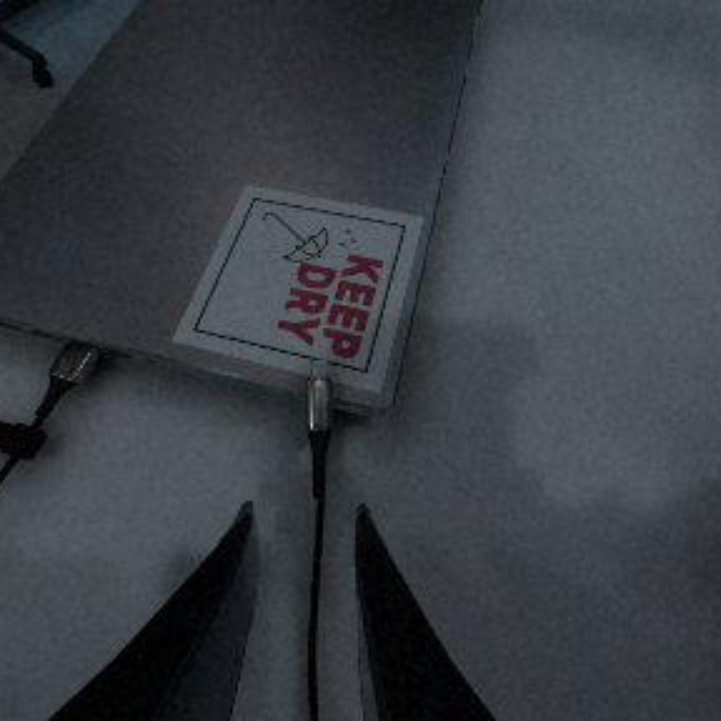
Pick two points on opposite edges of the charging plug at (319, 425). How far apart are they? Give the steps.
Real span ≈ 5.1 cm
Endpoints: (319, 360), (319, 500)
Apparent span = 500 − 360 = 140 px
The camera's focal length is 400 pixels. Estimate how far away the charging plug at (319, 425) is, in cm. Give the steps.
Depth = focal length × real span ÷ apparent span = 400 × 5.1 ÷ 140 = 14.6 cm
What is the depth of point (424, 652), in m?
0.063
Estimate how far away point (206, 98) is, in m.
0.230
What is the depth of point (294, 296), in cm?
17.5
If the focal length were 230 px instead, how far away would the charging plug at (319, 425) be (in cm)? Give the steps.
Depth = focal length × real span ÷ apparent span = 230 × 5.1 ÷ 140 = 8.4 cm
